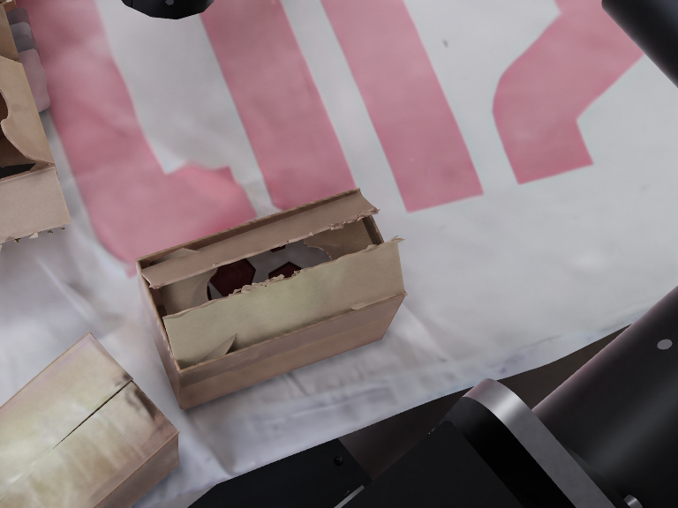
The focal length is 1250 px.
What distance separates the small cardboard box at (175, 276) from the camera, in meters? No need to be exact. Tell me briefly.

Around 1.0 meters.

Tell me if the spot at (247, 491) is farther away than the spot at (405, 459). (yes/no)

Yes.

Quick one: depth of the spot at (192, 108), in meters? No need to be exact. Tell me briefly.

About 1.3 meters from the camera.

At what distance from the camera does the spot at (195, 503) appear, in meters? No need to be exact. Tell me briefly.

Roughly 1.3 meters.

